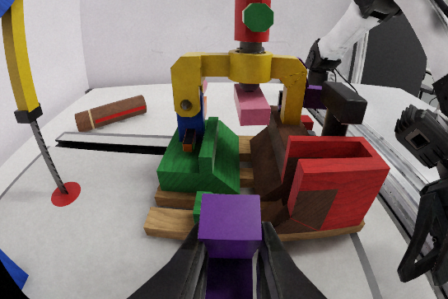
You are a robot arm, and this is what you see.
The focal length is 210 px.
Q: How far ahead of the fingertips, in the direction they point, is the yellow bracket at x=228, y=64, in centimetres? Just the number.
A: 8.8
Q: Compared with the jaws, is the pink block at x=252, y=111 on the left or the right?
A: right
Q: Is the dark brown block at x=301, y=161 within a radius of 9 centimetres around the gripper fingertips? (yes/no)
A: yes
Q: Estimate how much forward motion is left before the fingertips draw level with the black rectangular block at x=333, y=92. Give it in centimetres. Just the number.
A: 6.8
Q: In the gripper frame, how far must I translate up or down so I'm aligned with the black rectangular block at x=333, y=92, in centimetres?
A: up by 4.9
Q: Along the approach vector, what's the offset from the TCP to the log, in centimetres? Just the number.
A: 35.3
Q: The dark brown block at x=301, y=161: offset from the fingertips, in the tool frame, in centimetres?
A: right by 3.7; up by 2.5; forward by 2.4
